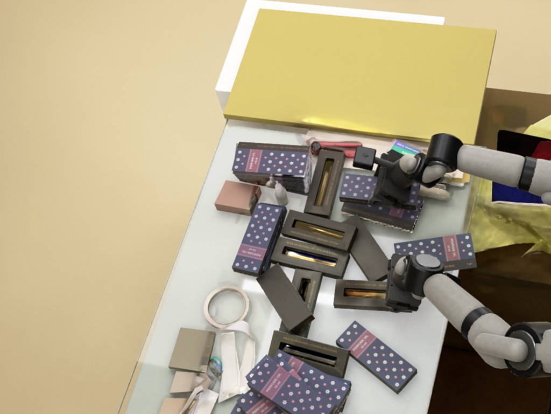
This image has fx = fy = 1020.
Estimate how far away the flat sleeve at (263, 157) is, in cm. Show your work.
Actual size ≈ 16.4 cm
Edge pixels: (235, 156), (307, 160)
Apparent size = √((307 - 235)² + (160 - 156)²) = 72 px
Depth = focal length × actual size / apparent size = 1020 × 16.4 / 72 = 232.3 cm
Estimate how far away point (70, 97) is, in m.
3.51
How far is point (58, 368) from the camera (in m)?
2.98
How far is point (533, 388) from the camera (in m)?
2.71
